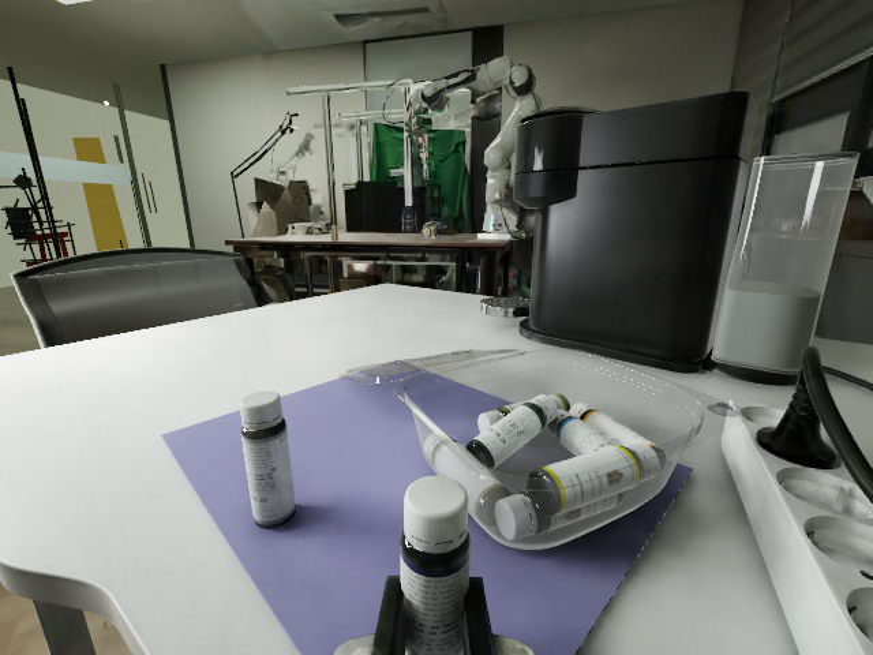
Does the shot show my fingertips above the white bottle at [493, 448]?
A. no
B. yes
A
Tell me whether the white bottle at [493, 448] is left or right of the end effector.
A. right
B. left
A
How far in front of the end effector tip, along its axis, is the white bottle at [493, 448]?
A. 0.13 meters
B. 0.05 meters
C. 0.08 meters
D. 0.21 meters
A
